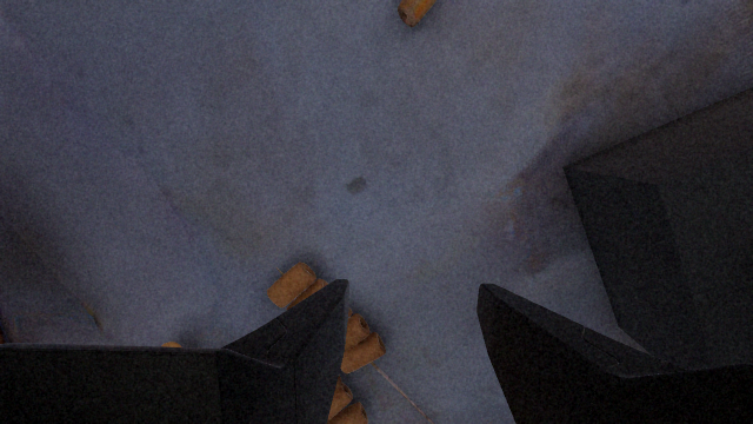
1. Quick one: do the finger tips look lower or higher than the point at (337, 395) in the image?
Higher
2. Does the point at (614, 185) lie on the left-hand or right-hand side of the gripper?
Right
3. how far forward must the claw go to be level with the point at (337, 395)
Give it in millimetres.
139 mm
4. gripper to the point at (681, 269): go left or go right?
Right
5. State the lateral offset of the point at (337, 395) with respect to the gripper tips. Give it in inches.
Left: 1.8 in
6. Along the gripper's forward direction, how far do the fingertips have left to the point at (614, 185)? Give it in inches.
3.9 in
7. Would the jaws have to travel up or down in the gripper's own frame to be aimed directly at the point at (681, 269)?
Down
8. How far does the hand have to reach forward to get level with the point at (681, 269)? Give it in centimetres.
6.3 cm
